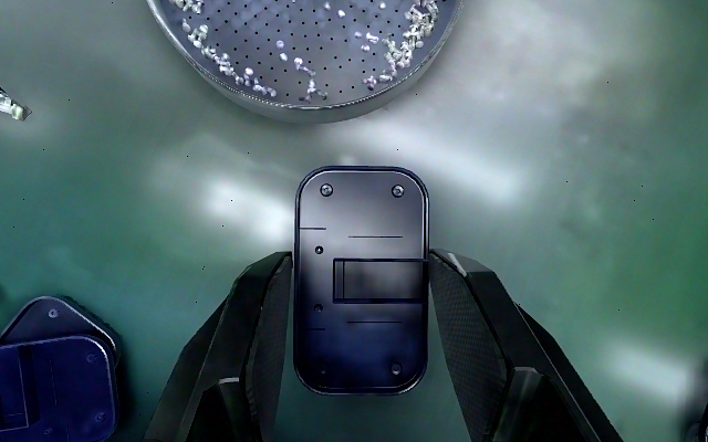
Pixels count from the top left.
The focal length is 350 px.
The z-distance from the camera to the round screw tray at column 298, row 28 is 132 millimetres.
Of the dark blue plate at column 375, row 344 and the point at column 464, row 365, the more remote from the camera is the dark blue plate at column 375, row 344.
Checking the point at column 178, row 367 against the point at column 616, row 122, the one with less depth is the point at column 178, row 367.
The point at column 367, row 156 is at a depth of 142 millimetres.
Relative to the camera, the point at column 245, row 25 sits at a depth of 131 millimetres.
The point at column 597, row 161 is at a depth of 147 millimetres.
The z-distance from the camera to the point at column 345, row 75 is 133 millimetres.
